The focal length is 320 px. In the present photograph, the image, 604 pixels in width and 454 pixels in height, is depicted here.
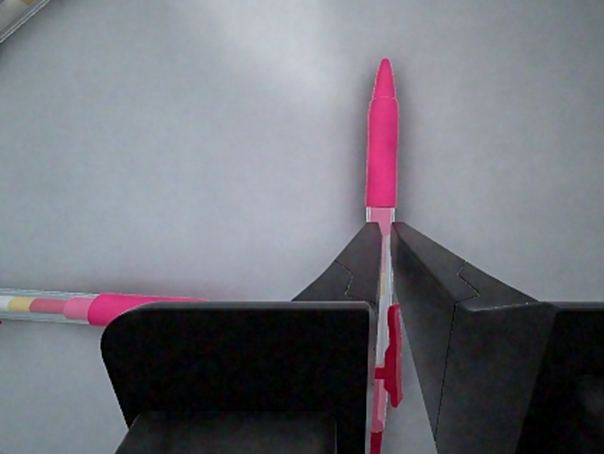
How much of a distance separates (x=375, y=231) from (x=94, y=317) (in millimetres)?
106

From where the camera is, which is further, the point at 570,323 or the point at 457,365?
the point at 457,365

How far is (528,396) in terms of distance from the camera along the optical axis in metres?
0.04

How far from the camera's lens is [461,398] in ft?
0.18

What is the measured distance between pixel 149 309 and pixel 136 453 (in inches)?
0.62

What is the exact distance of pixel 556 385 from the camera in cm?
3.5

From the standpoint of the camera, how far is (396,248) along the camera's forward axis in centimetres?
9.1

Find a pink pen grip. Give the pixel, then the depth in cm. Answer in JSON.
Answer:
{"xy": [378, 198], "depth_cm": 11.3}

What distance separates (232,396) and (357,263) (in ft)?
0.13

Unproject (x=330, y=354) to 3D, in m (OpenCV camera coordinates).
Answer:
(0.004, 0.013, 0.036)

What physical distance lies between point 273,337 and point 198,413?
1.5 cm

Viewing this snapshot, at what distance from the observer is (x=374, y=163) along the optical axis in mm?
113

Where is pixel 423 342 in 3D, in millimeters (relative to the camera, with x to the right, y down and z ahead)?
(29, 26, 74)

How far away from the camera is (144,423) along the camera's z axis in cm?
4.3

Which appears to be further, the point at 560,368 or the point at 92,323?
the point at 92,323

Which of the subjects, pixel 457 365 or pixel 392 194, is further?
pixel 392 194

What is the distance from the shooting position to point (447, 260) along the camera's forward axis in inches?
2.77

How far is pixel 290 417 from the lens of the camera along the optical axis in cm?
4.1
